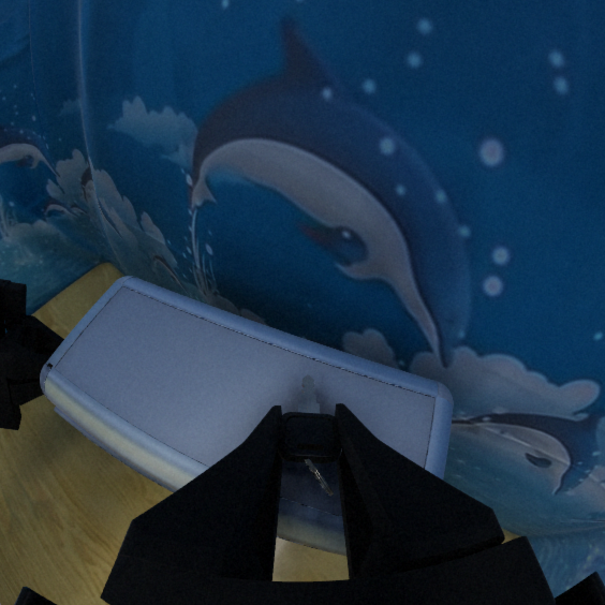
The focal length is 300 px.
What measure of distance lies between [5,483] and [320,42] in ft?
2.033

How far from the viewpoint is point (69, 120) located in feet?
0.864

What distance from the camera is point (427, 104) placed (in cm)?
8.2

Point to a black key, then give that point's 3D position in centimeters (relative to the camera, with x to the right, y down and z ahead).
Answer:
(318,440), at (0.5, 4.6, 9.3)

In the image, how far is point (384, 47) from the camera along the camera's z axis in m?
0.074

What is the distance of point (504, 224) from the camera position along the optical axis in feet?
0.306

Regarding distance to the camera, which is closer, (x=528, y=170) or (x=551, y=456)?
(x=528, y=170)

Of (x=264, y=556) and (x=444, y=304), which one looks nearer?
(x=264, y=556)

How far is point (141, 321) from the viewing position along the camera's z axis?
0.480ft

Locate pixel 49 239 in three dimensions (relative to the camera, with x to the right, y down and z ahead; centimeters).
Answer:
(-49.4, -12.3, 43.7)

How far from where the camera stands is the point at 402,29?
0.216 feet

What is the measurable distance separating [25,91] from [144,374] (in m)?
0.495

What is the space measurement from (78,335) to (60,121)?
36.2cm

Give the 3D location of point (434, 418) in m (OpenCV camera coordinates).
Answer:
(0.063, 0.054, 0.125)

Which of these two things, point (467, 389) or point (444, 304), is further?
point (467, 389)

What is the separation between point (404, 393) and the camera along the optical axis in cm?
13.5

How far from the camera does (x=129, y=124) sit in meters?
0.181

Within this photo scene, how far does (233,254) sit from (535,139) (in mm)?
190
